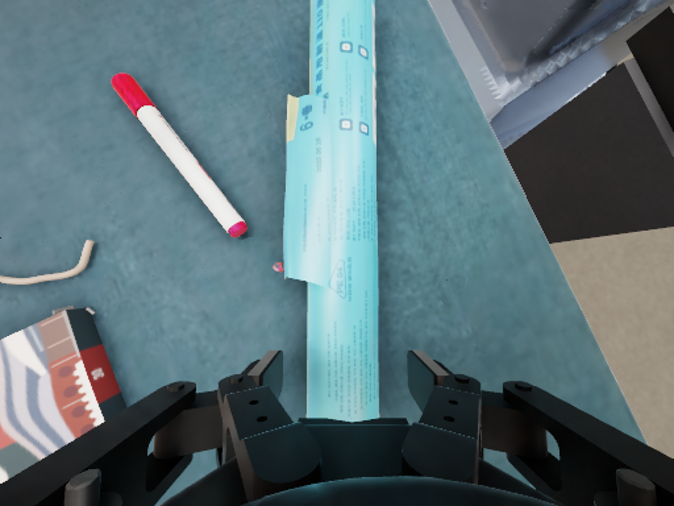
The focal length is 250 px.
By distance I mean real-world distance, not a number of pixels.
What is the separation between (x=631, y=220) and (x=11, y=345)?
0.503m

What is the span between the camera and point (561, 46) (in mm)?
313

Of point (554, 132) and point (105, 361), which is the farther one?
point (554, 132)

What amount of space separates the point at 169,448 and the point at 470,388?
10.1 centimetres

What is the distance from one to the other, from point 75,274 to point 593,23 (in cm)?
57.1

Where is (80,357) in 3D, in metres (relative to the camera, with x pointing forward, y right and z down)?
(0.165, -0.166, 0.068)

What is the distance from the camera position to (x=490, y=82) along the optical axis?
369 millimetres

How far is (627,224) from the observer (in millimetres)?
243

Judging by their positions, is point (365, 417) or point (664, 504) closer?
point (664, 504)

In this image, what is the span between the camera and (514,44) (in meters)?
0.329

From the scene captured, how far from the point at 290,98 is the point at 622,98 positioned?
274 millimetres

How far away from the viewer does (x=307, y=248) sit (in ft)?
0.478

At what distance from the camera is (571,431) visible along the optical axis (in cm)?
6.4

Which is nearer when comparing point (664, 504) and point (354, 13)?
point (664, 504)

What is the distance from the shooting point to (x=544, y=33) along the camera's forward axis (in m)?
0.297

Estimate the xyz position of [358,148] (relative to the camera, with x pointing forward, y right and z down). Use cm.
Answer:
(15.0, 1.3, -6.2)

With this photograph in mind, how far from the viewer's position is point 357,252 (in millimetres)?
144
